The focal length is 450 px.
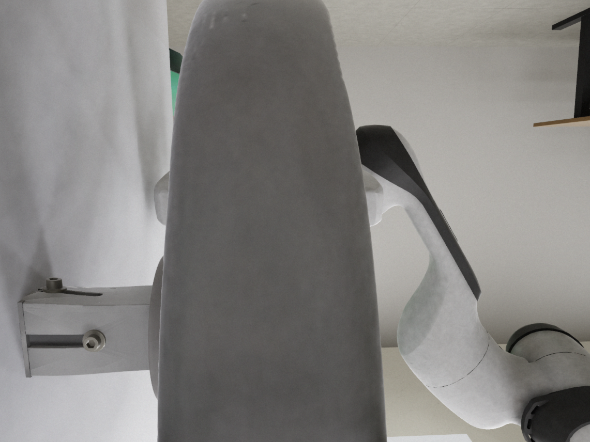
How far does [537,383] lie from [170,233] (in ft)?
1.966

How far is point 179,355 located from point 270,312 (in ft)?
0.056

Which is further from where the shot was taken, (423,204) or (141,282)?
(423,204)

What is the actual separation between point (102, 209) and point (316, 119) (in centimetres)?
23.8

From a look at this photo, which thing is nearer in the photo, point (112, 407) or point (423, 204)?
point (112, 407)

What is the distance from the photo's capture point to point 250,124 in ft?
0.296

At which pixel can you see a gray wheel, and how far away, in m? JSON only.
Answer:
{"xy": [297, 395], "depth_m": 0.075}

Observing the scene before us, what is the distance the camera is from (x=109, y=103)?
30.8 centimetres

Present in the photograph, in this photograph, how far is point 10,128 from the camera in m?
0.190

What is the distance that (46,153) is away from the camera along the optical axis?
8.67 inches

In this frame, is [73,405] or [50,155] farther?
[73,405]

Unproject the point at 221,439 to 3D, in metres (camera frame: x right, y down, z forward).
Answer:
(-0.012, 0.036, 0.074)

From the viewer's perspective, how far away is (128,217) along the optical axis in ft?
1.129

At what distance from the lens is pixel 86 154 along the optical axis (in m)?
0.268

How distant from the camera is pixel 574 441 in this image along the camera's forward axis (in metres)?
0.494

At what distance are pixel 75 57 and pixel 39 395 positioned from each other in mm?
181

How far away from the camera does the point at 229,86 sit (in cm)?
9.6

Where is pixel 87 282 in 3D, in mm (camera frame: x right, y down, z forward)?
(-123, 37, 266)
